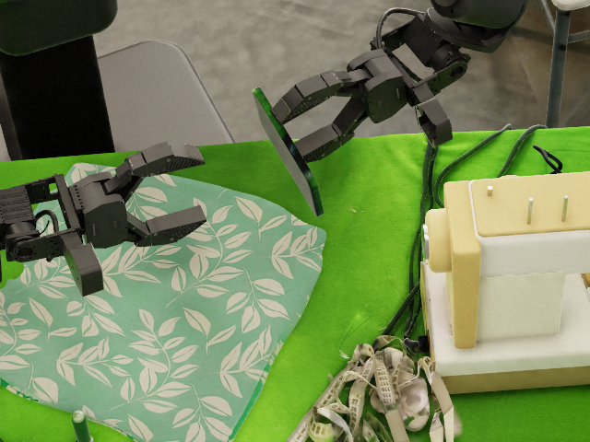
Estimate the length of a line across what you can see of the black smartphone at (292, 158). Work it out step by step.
True span ≈ 18.7 cm
Edge pixels: (251, 90), (324, 212)
Apparent span = sqrt((324 - 251)^2 + (212 - 90)^2) = 142 px
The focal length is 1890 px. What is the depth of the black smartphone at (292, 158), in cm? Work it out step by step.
Depth = focal length * true span / apparent span = 1890 * 18.7 / 142 = 248.9 cm
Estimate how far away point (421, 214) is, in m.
2.554
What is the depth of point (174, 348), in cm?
244.2
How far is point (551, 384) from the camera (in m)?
2.373
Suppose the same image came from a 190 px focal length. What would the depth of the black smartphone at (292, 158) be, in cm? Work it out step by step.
Depth = focal length * true span / apparent span = 190 * 18.7 / 142 = 25.0 cm
